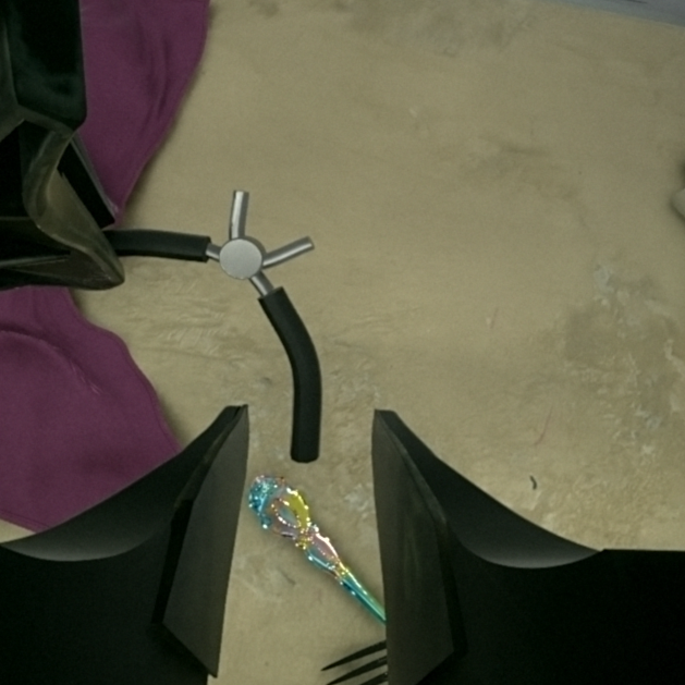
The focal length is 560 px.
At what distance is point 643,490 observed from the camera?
0.320 m

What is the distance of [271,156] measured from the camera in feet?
1.207

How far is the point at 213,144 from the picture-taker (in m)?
0.365

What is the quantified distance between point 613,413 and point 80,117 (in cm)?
33.4

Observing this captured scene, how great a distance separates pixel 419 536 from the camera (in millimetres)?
90

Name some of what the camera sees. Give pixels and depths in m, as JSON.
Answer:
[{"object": "iridescent rainbow spoon", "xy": [276, 494], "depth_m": 0.289}]

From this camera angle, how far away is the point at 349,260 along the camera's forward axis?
0.348 meters

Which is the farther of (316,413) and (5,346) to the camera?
(5,346)

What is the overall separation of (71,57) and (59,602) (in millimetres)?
70

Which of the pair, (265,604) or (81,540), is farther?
(265,604)

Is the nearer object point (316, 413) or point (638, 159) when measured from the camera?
point (316, 413)

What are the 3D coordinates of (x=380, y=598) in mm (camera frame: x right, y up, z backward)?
(19, -130, -281)

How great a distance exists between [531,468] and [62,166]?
0.894ft

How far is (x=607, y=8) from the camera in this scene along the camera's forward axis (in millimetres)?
489

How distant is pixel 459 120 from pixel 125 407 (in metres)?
0.294

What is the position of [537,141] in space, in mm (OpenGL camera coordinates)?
(139, 144, -403)

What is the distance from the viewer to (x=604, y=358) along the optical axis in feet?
1.140

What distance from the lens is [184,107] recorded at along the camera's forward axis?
0.372 metres
